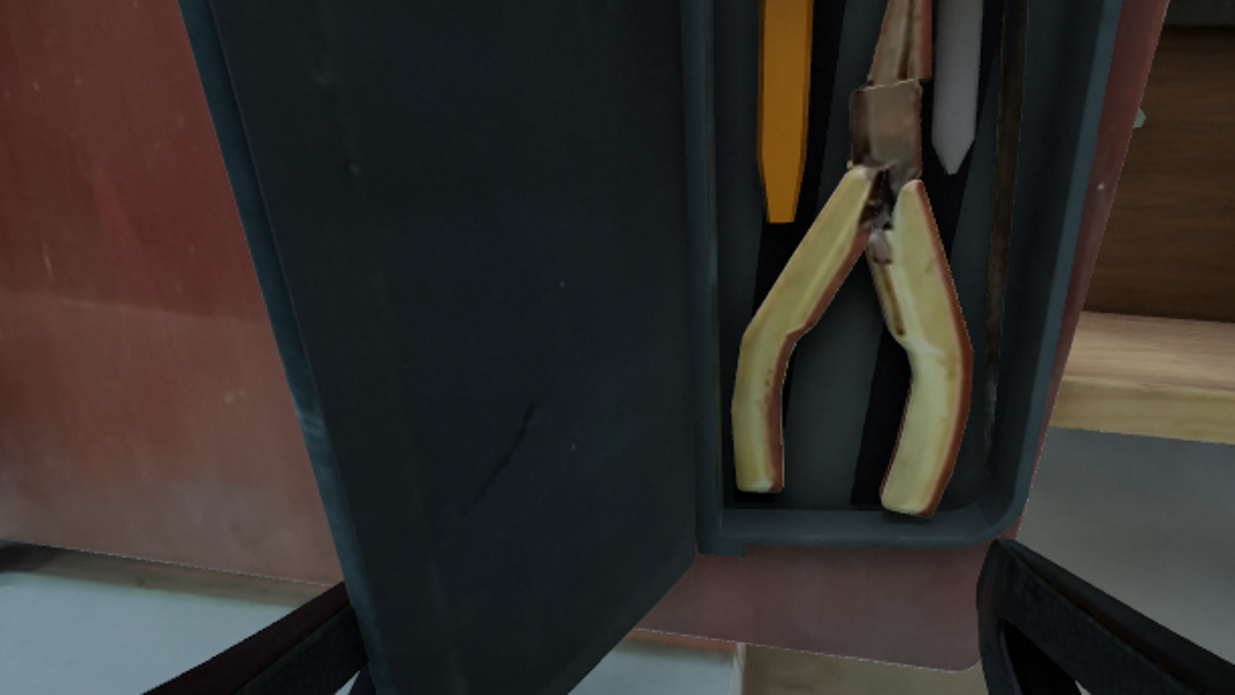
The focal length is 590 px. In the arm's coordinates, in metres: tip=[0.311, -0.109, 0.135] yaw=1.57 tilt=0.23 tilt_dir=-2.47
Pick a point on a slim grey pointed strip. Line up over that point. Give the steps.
Slim grey pointed strip: at (963, 57)
Going straight down, the gripper lands at: (733, 434)
Gap right in the picture ≈ 0.045 m
Gap up in the picture ≈ 0.086 m
Picture right, in the arm's axes = (cos(yaw), sin(yaw)) = (cos(1.57), sin(1.57)) = (0.001, 1.000)
Picture up, in the arm's axes = (-sin(yaw), cos(yaw)) = (-1.000, 0.001)
Move = gap right · picture right + gap up · picture up = 0.045 · (0.001, 1.000) + 0.086 · (-1.000, 0.001) = (-0.086, 0.045) m
Goal = tip + move = (0.311, -0.109) + (-0.086, 0.045) = (0.225, -0.064) m
Distance to move = √((-0.086)² + 0.045²) = 0.097 m
Already lined up (within 0.02 m)? 0.097 ≥ 0.02, so no
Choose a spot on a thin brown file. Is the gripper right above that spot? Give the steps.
Thin brown file: at (1009, 61)
Going straight down, the gripper lands at: (733, 434)
Gap right in the picture ≈ 0.055 m
Gap up in the picture ≈ 0.085 m
Picture right, in the arm's axes = (cos(yaw), sin(yaw)) = (cos(1.57), sin(1.57)) = (0.001, 1.000)
Picture up, in the arm's axes = (-sin(yaw), cos(yaw)) = (-1.000, 0.001)
Move = gap right · picture right + gap up · picture up = 0.055 · (0.001, 1.000) + 0.085 · (-1.000, 0.001) = (-0.085, 0.055) m
Goal = tip + move = (0.311, -0.109) + (-0.085, 0.055) = (0.226, -0.054) m
Distance to move = √((-0.085)² + 0.055²) = 0.101 m
Lined up (within 0.02 m)? 0.101 ≥ 0.02, so no
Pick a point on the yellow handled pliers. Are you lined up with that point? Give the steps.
Yellow handled pliers: at (922, 322)
Going straight down, the gripper lands at: (733, 434)
Gap right in the picture ≈ 0.043 m
Gap up in the picture ≈ 0.031 m
Picture right, in the arm's axes = (cos(yaw), sin(yaw)) = (cos(1.57), sin(1.57)) = (0.001, 1.000)
Picture up, in the arm's axes = (-sin(yaw), cos(yaw)) = (-1.000, 0.001)
Move = gap right · picture right + gap up · picture up = 0.043 · (0.001, 1.000) + 0.031 · (-1.000, 0.001) = (-0.031, 0.043) m
Goal = tip + move = (0.311, -0.109) + (-0.031, 0.043) = (0.280, -0.066) m
Distance to move = √((-0.031)² + 0.043²) = 0.053 m
Lined up (within 0.02 m)? 0.053 ≥ 0.02, so no
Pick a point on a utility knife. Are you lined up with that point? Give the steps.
Utility knife: at (777, 65)
Going straight down, the gripper lands at: (733, 434)
Gap right in the picture ≈ 0.007 m
Gap up in the picture ≈ 0.084 m
Picture right, in the arm's axes = (cos(yaw), sin(yaw)) = (cos(1.57), sin(1.57)) = (0.001, 1.000)
Picture up, in the arm's axes = (-sin(yaw), cos(yaw)) = (-1.000, 0.001)
Move = gap right · picture right + gap up · picture up = 0.007 · (0.001, 1.000) + 0.084 · (-1.000, 0.001) = (-0.084, 0.007) m
Goal = tip + move = (0.311, -0.109) + (-0.084, 0.007) = (0.227, -0.102) m
Distance to move = √((-0.084)² + 0.007²) = 0.084 m
Lined up (within 0.02 m)? 0.084 ≥ 0.02, so no
